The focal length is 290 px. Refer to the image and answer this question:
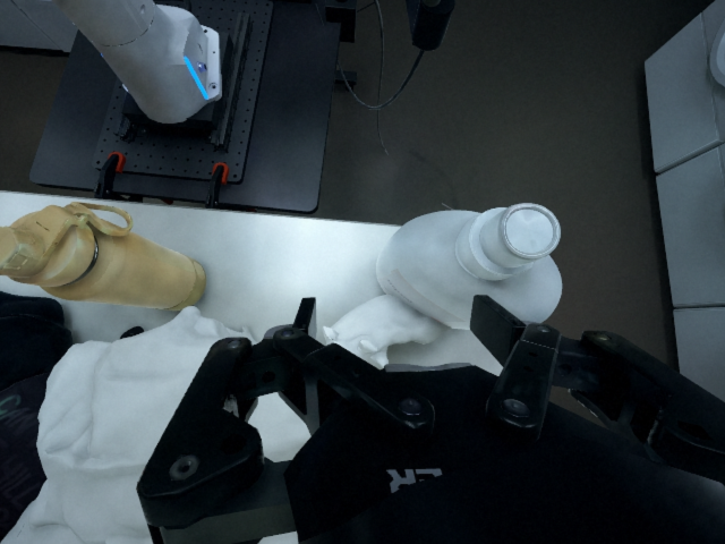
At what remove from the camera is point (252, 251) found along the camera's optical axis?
1.619 ft

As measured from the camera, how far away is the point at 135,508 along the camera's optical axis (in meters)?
0.239

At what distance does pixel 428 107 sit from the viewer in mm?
1639

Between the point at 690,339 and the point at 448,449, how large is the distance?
196.3 cm

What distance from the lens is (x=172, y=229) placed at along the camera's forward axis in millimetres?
491

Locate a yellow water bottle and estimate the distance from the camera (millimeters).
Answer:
[176, 282], 390 millimeters

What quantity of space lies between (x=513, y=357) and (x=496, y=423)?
0.028m

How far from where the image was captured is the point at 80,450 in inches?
10.26

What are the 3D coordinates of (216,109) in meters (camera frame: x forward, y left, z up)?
(0.548, 0.288, 0.318)

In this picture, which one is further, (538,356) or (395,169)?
(395,169)

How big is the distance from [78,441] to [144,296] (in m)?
0.156

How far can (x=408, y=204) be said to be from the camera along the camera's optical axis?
59.95 inches

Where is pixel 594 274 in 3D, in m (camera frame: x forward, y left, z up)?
(1.517, -1.173, -0.015)

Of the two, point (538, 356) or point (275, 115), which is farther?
point (275, 115)

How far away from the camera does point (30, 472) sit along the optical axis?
0.327 m

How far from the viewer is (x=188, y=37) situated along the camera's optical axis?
0.480 metres

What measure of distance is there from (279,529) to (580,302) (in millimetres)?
1803

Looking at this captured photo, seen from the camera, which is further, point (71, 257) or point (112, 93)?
point (112, 93)
